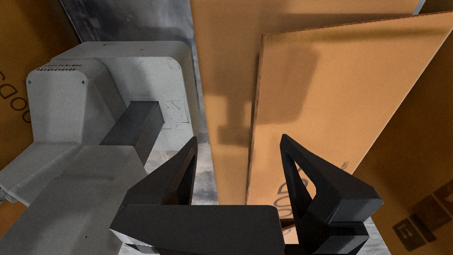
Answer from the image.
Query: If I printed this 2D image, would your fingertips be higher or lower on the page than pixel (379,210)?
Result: The fingertips are higher in the 2D image.
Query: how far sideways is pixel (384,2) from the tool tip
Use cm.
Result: Roughly 10.4 cm to the right.
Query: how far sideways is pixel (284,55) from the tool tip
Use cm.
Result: Roughly 3.3 cm to the right.
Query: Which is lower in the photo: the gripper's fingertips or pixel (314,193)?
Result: Pixel (314,193) is lower in the photo.
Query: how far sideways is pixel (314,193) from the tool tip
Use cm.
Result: Roughly 13.2 cm to the right.
